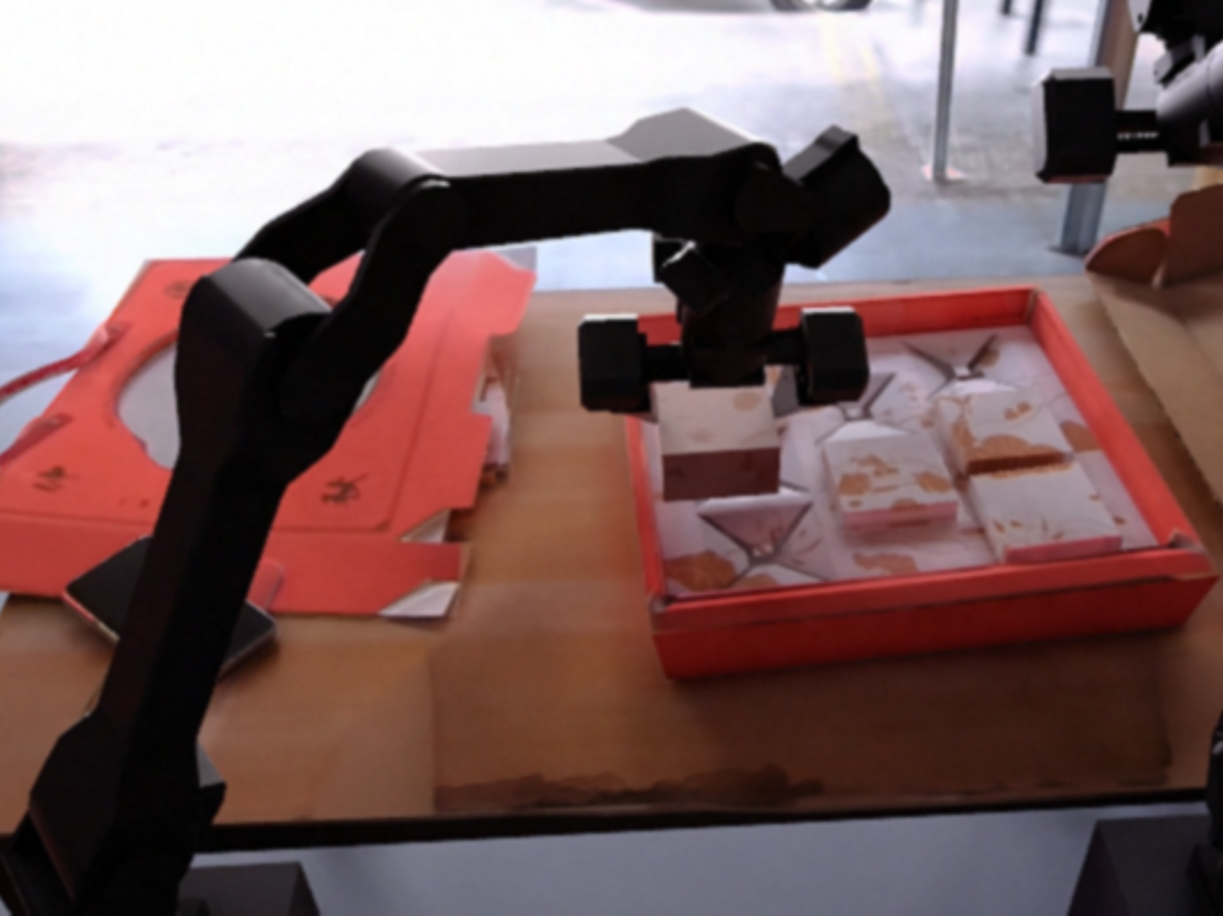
I'd like the distance from the camera to the small white box at column 907, row 478.
Answer:
About 913 mm
Can you tell whether the small white box at column 907, row 478 is broader than 140 mm?
Answer:
Nope
What's the distance to the flat red packaging at column 28, row 377 from the camera position?
Answer:
About 1086 mm
